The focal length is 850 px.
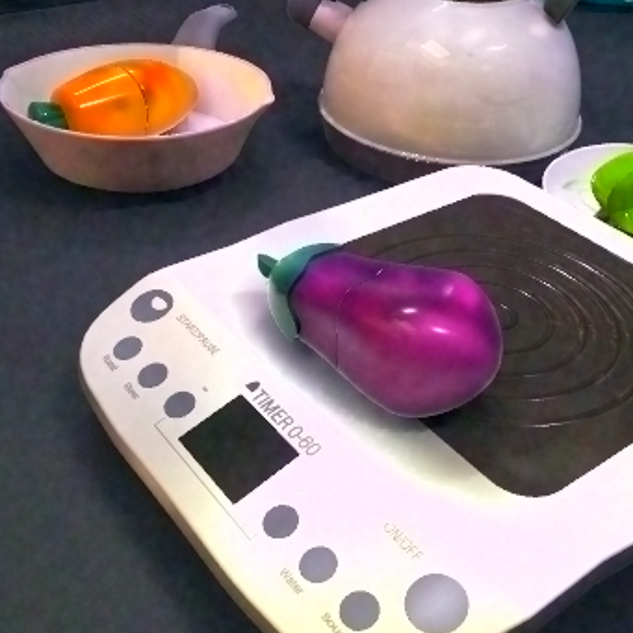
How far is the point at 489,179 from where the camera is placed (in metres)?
0.325

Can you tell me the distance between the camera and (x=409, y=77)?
14.17 inches

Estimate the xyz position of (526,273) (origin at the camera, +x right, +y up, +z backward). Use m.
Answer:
(0.068, 0.014, -0.273)

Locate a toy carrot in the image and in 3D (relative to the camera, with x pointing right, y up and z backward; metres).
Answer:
(175,101), at (-0.066, 0.100, -0.395)

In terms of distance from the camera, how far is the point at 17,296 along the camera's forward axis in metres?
0.310

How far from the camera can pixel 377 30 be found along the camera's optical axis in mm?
369

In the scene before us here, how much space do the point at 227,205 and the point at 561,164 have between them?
0.149m

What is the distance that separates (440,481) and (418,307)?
4.2 cm

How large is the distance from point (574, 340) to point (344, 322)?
0.077 m

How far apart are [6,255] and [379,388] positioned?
0.187 m

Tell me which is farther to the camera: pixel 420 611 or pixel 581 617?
pixel 581 617

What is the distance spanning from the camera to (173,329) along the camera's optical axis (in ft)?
0.812

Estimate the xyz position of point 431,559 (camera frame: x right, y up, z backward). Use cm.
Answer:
(2.5, -5.3, -18.4)

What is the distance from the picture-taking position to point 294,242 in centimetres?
28.5

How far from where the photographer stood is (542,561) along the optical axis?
0.185m

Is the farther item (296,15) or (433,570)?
(296,15)

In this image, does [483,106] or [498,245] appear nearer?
[498,245]

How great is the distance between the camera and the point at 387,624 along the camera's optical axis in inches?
6.94

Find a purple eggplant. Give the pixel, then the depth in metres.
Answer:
(401, 333), 0.200 metres
